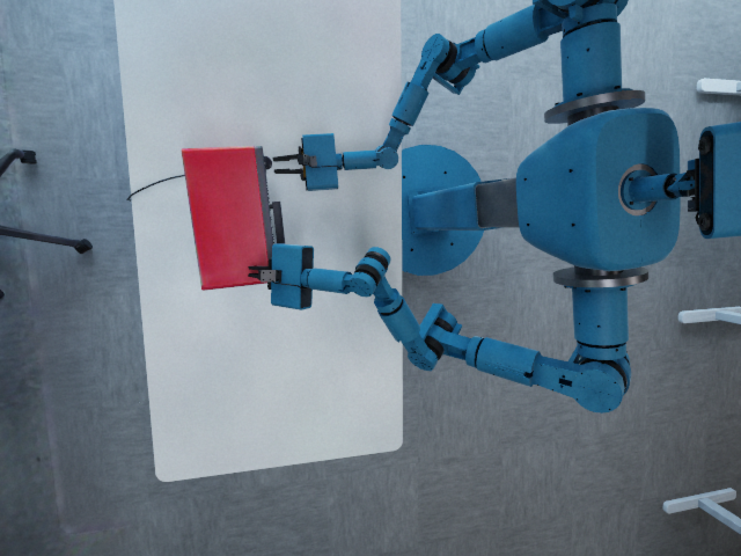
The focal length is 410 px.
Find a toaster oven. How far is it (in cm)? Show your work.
Position in the image: (215, 213)
Opposite edges: (226, 147), (246, 285)
Size in pixels = √((246 − 226)² + (285 − 147)²) = 139 px
Actual size ≈ 33.0 cm
Distance = focal length × actual size / size in pixels = 410 × 33.0 / 139 = 97.3 cm
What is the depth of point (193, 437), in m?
1.21
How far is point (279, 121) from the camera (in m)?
1.16
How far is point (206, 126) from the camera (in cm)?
111.5
